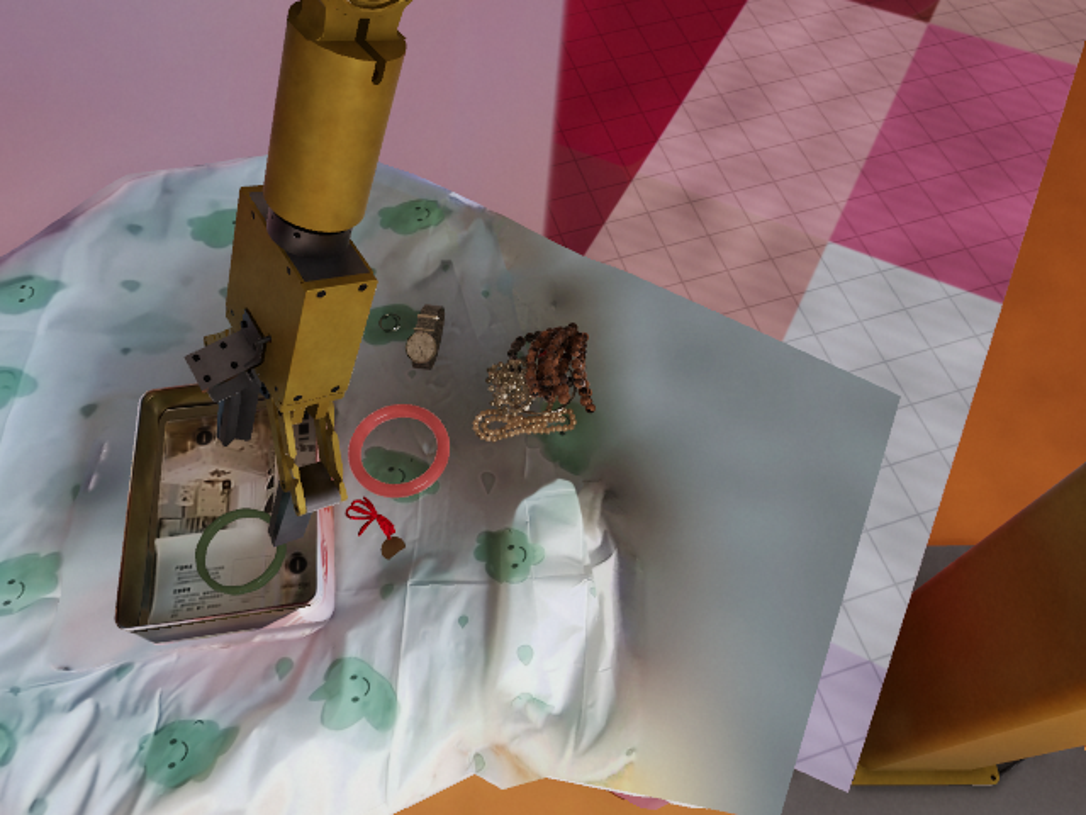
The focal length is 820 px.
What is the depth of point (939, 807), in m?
1.039
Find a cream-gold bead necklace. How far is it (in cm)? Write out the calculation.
Pixel: (528, 428)
Opposite edges: (473, 426), (573, 426)
Apparent size = 573 - 473 = 100 px
True size ≈ 8.5 cm
Distance = focal length · true size / apparent size = 820 · 8.5 / 100 = 69.7 cm
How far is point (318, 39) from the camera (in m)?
0.335
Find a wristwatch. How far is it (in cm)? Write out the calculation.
Pixel: (419, 345)
Opposite edges: (416, 368), (432, 305)
Apparent size = √((432 - 416)² + (368 - 305)²) = 65 px
True size ≈ 5.8 cm
Distance = focal length · true size / apparent size = 820 · 5.8 / 65 = 73.2 cm
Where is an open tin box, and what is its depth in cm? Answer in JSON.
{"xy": [141, 562], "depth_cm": 63.8}
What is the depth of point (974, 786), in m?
1.049
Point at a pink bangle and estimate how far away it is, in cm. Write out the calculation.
Pixel: (413, 486)
Opposite edges: (348, 450), (449, 450)
Apparent size = 449 - 348 = 101 px
True size ≈ 8.5 cm
Distance = focal length · true size / apparent size = 820 · 8.5 / 101 = 69.0 cm
